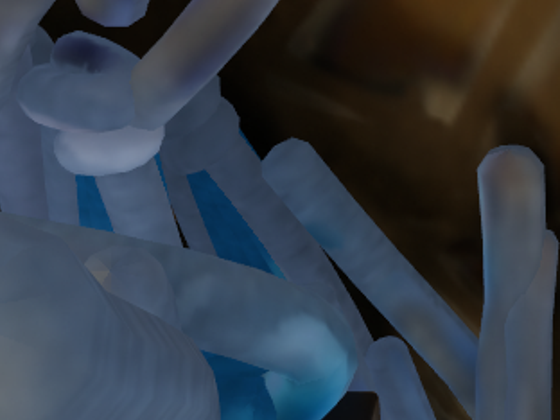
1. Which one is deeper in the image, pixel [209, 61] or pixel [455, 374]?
pixel [455, 374]
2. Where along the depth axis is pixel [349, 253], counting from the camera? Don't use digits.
four inches
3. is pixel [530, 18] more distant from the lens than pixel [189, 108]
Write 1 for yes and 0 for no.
0
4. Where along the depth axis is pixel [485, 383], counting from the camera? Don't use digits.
four inches
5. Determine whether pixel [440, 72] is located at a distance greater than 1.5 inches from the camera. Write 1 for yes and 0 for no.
1
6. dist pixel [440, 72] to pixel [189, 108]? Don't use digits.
one inch
